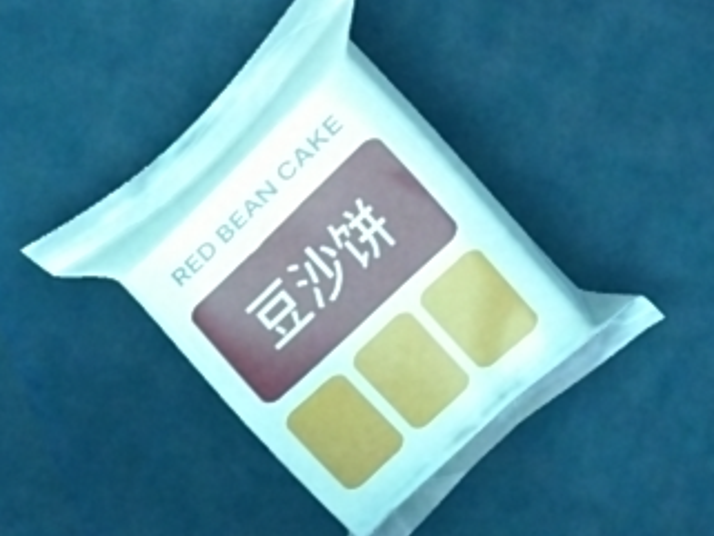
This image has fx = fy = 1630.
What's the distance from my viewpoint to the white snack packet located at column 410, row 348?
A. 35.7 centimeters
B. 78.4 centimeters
A
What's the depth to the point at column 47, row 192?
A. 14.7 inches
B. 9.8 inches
A
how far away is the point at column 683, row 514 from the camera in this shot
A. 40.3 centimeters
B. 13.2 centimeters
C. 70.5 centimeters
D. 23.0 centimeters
A
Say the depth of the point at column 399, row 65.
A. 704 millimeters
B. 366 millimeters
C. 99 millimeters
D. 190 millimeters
B
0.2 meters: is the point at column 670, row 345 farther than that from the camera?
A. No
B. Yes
B
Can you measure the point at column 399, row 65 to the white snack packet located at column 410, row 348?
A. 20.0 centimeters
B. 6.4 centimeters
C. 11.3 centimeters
B
